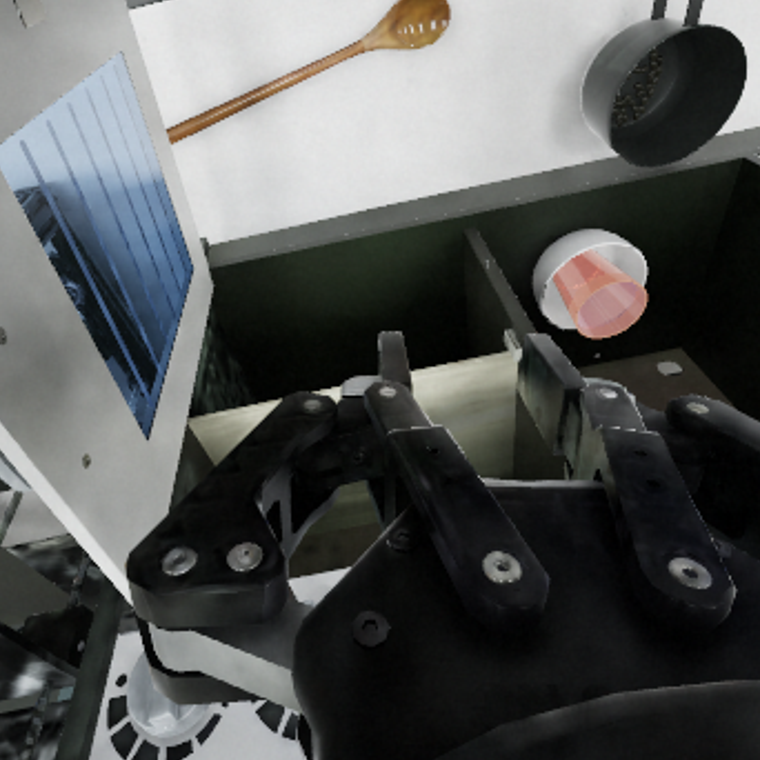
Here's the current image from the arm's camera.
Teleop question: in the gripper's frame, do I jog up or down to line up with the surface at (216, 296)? down
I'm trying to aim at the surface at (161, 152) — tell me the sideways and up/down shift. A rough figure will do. 20 centimeters left and 5 centimeters up
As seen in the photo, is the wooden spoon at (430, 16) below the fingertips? no
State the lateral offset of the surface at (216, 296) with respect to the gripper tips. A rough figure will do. 20 centimeters left
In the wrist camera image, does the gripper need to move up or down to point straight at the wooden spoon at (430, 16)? up
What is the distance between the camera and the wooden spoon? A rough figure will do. roughly 48 centimeters
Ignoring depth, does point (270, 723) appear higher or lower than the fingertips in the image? lower
